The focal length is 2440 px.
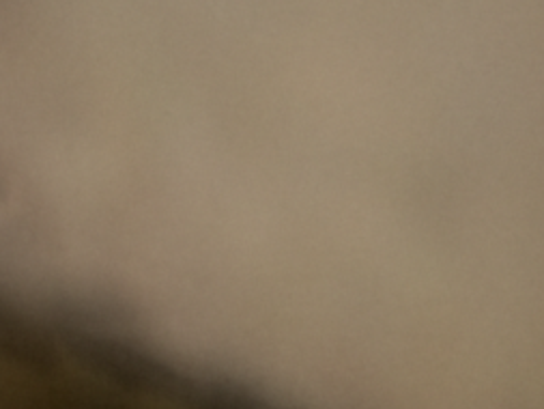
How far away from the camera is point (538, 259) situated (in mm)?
2095

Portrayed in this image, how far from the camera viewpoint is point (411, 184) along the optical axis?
213.4 centimetres

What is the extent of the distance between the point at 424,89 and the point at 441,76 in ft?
0.07

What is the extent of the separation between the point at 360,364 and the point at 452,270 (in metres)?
0.16

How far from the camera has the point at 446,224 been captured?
213.3cm

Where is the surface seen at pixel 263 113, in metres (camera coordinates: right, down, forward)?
(-0.008, -0.082, 2.193)

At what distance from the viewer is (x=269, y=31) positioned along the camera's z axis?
215.3 cm

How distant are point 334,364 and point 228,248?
147 mm

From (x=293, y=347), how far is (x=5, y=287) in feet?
1.13

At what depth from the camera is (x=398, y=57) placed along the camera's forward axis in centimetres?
208.7

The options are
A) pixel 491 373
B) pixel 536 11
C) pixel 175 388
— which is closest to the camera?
pixel 536 11

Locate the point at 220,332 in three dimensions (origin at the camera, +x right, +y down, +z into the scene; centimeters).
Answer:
(-4.9, 12.2, 232.9)

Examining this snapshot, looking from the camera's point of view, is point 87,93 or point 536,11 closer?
point 536,11

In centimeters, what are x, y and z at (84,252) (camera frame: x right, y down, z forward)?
(-18.3, 4.7, 238.7)

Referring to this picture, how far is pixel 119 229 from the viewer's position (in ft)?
7.71

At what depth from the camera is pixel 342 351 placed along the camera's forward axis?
88.85 inches

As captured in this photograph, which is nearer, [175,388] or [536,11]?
[536,11]

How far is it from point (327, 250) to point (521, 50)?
30.5 centimetres

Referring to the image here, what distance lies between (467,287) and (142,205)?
34.9cm

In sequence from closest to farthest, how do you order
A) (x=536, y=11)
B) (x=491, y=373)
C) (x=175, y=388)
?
1. (x=536, y=11)
2. (x=491, y=373)
3. (x=175, y=388)

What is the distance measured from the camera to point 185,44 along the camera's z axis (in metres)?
2.21

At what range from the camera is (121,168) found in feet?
7.60
